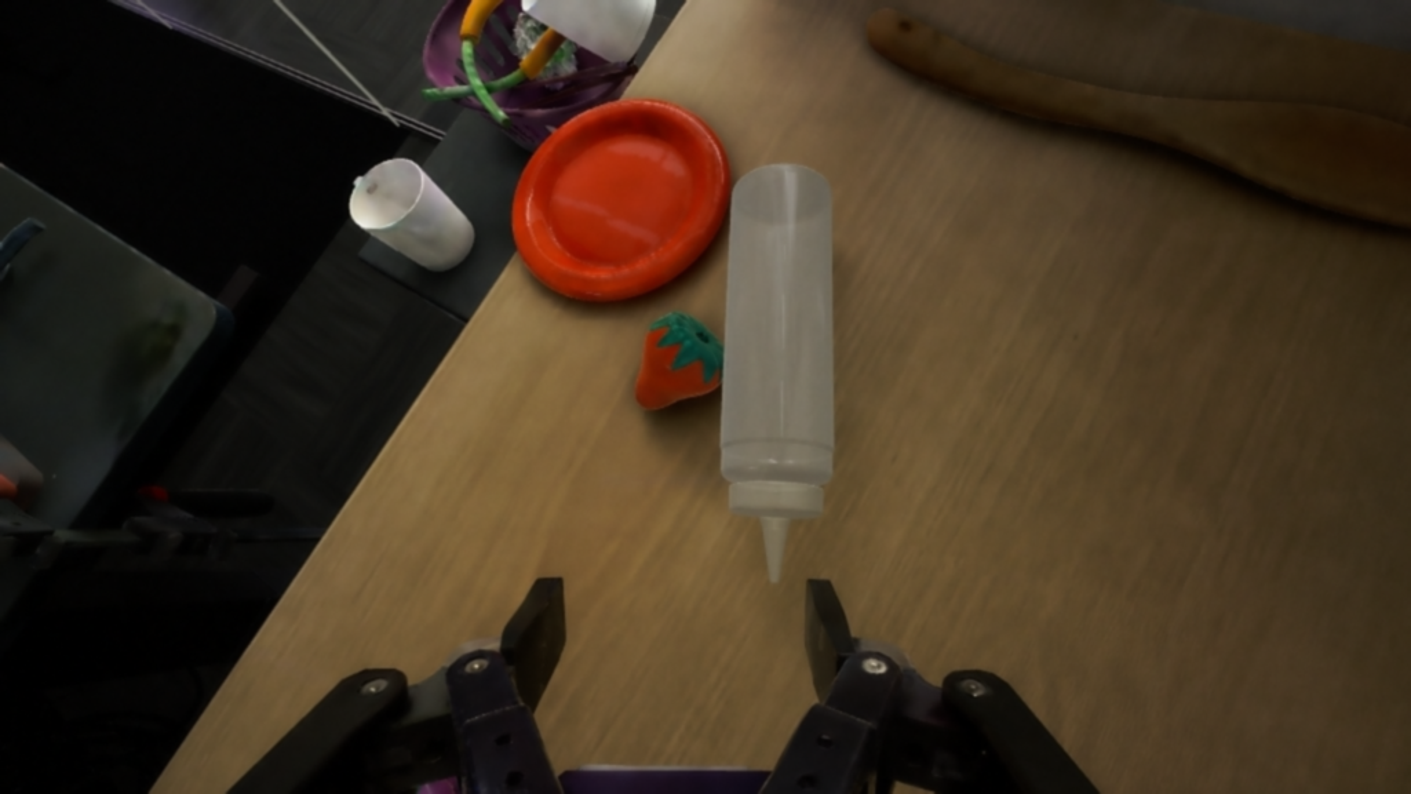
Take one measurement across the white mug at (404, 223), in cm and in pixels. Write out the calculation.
True size ≈ 7.1 cm
Edge pixels: (384, 243), (440, 189)
Size in the image = sqrt((440 - 384)^2 + (243 - 189)^2) = 78 px
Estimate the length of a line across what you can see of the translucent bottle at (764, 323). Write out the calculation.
True size ≈ 4.9 cm
Edge pixels: (724, 322), (832, 326)
Size in the image = sqrt((832 - 724)^2 + (326 - 322)^2) = 108 px
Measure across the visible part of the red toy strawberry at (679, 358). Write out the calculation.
True size ≈ 4.2 cm
Edge pixels: (678, 399), (682, 313)
Size in the image = sqrt((682 - 678)^2 + (399 - 313)^2) = 86 px
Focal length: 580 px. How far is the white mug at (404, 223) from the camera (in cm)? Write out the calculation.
Depth = focal length * true size / size in the image = 580 * 7.1 / 78 = 52.8 cm
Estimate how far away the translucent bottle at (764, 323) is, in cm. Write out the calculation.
Depth = focal length * true size / size in the image = 580 * 4.9 / 108 = 26.3 cm
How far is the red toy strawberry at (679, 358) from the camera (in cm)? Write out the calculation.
Depth = focal length * true size / size in the image = 580 * 4.2 / 86 = 28.3 cm
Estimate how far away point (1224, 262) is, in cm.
26.5
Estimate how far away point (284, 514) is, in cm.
123.3
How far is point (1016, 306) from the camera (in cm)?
28.0
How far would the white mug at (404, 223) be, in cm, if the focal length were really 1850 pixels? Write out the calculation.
Depth = focal length * true size / size in the image = 1850 * 7.1 / 78 = 168.4 cm
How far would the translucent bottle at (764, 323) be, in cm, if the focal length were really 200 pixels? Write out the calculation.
Depth = focal length * true size / size in the image = 200 * 4.9 / 108 = 9.1 cm
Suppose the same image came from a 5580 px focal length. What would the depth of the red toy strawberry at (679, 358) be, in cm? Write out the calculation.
Depth = focal length * true size / size in the image = 5580 * 4.2 / 86 = 272.5 cm
